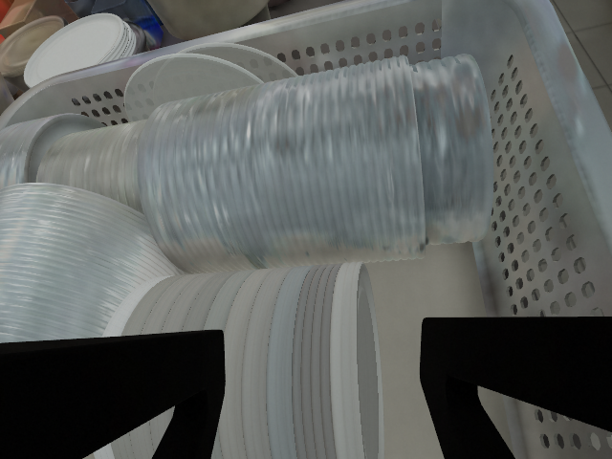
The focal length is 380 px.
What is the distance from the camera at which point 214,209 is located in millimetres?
225

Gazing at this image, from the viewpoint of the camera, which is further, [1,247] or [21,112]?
[21,112]

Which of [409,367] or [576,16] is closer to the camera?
[409,367]

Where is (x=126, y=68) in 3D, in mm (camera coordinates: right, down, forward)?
(-154, -139, 326)

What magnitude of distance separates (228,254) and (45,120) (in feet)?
0.602

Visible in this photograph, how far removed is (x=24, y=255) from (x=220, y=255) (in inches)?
4.27

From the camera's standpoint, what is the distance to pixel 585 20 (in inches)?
57.61

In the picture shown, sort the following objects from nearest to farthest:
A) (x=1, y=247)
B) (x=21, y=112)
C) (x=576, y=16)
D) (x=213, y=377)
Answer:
(x=213, y=377) < (x=1, y=247) < (x=21, y=112) < (x=576, y=16)

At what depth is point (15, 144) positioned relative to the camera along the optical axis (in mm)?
275

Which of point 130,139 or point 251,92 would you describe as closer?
point 251,92

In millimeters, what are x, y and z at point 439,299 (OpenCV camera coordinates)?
(97, 51, 274)

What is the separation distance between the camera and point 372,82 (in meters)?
0.210

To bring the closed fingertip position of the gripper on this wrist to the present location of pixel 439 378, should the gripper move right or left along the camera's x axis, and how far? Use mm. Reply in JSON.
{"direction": "right", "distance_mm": 21}

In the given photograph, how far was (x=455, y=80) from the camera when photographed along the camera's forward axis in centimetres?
20.8

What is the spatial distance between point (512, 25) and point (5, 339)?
1.123 feet

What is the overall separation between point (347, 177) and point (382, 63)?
0.247 feet

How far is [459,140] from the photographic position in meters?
0.201

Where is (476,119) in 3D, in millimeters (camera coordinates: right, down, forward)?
(90, -58, 199)

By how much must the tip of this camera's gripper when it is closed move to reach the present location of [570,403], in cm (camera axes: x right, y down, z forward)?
(2.3, -1.0, -4.5)

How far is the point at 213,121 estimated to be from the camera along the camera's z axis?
0.750 ft

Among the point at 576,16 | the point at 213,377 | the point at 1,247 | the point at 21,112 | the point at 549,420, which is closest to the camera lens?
the point at 213,377

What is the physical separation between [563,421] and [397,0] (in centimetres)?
27.6

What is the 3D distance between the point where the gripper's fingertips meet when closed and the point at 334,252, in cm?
15.4

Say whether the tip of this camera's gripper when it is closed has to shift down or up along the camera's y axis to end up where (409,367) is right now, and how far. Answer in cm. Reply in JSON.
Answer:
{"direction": "down", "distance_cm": 6.7}

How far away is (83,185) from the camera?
0.265 metres

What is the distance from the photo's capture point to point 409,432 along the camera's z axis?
24.0 centimetres

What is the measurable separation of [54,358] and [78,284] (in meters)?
0.216
